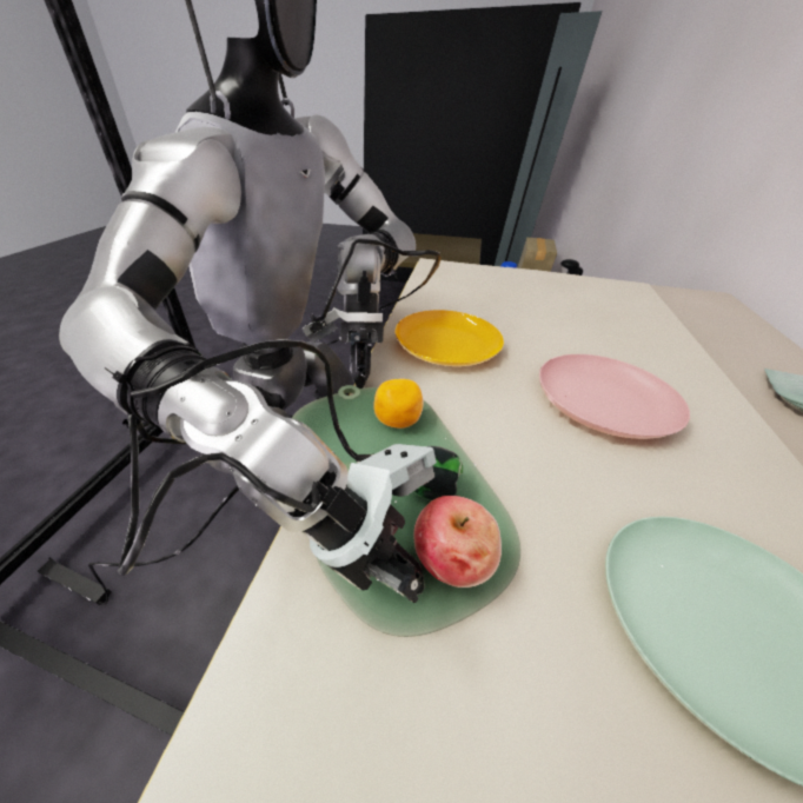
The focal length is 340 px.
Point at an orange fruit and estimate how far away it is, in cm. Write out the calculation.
Location: (406, 399)
Opposite edges: (398, 379), (398, 428)
Apparent size = 428 - 379 = 49 px
Physical size ≈ 6.3 cm
Depth = focal length * physical size / apparent size = 340 * 6.3 / 49 = 43.7 cm
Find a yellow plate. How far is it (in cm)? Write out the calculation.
Location: (483, 340)
Opposite edges: (396, 337), (502, 337)
Apparent size = 502 - 396 = 106 px
Physical size ≈ 19.1 cm
Depth = focal length * physical size / apparent size = 340 * 19.1 / 106 = 61.3 cm
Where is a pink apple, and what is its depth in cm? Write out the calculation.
Location: (443, 537)
Opposite edges: (414, 541), (501, 541)
Apparent size = 501 - 414 = 87 px
Physical size ≈ 7.0 cm
Depth = focal length * physical size / apparent size = 340 * 7.0 / 87 = 27.4 cm
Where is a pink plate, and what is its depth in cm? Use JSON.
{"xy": [623, 403], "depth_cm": 50.2}
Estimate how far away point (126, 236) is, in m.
0.280
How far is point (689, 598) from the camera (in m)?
0.301
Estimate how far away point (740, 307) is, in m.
0.761
